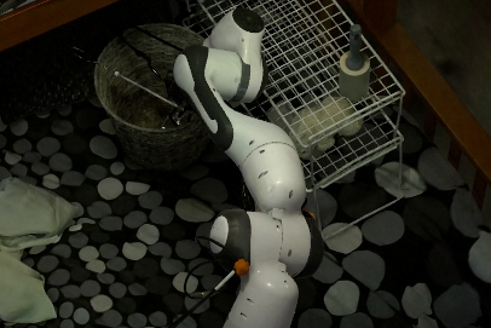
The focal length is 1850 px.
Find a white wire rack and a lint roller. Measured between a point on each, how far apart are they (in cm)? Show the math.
White wire rack: at (322, 183), depth ≈ 397.4 cm
Lint roller: at (351, 62), depth ≈ 378.0 cm
Gap across the image ≈ 25.9 cm
Depth gap = 397.4 - 378.0 = 19.4 cm
Straight-line distance = √(gap across the image² + depth gap²) = √(25.9² + 19.4²) = 32.4 cm
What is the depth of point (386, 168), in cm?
414.1
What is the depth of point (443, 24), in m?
5.417
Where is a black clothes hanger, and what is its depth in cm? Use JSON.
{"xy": [116, 24], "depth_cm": 403.7}
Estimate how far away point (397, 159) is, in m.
4.141
